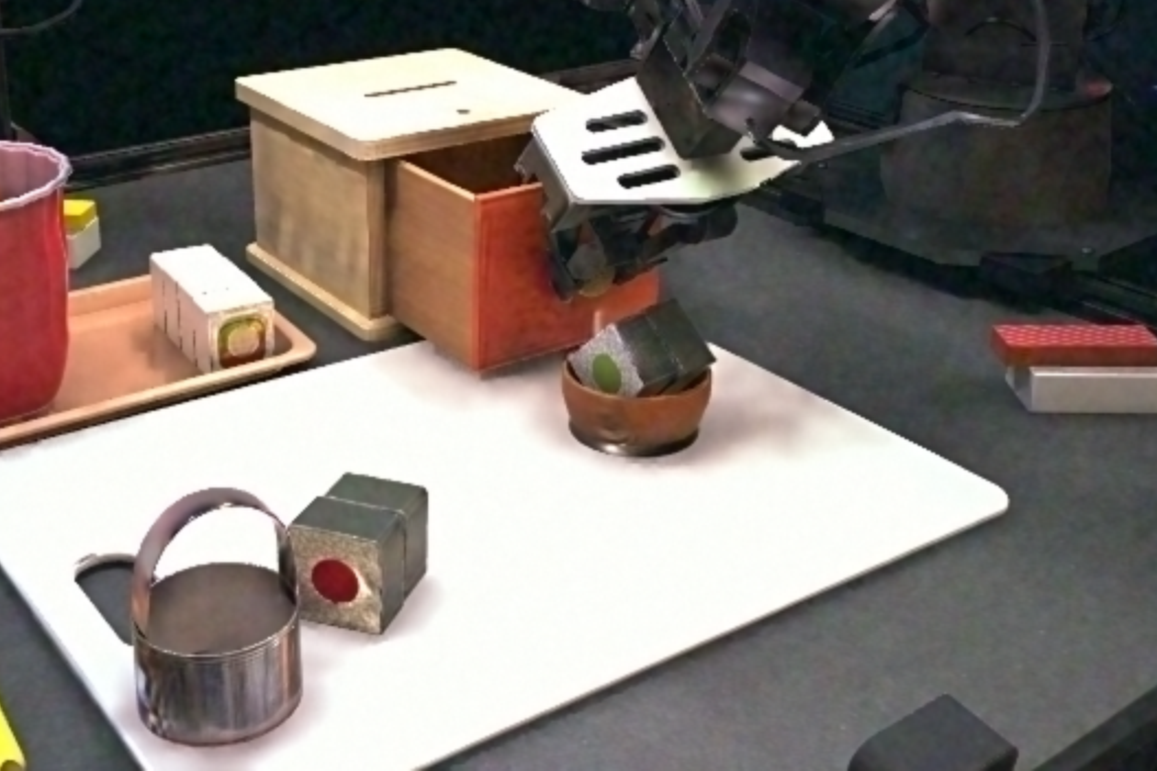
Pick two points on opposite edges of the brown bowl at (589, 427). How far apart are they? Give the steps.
True size ≈ 6.1 cm
Opposite edges: (564, 396), (702, 417)
Size in the image = √((702 - 564)² + (417 - 396)²) = 140 px
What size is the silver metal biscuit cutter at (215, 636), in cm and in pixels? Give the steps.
True size ≈ 8.1 cm
Opposite edges: (210, 488), (219, 746)
Size in the image = √((219 - 210)² + (746 - 488)²) = 258 px
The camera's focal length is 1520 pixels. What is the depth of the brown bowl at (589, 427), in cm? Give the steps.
Depth = focal length × true size / size in the image = 1520 × 6.1 / 140 = 66.2 cm
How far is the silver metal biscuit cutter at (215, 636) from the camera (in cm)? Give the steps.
Depth = focal length × true size / size in the image = 1520 × 8.1 / 258 = 47.7 cm
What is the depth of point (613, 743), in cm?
49.5
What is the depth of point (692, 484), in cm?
64.3
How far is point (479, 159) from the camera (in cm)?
84.6
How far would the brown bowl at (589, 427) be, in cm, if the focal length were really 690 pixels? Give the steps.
Depth = focal length × true size / size in the image = 690 × 6.1 / 140 = 30.1 cm
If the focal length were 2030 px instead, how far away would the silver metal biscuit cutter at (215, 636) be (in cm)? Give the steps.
Depth = focal length × true size / size in the image = 2030 × 8.1 / 258 = 63.7 cm
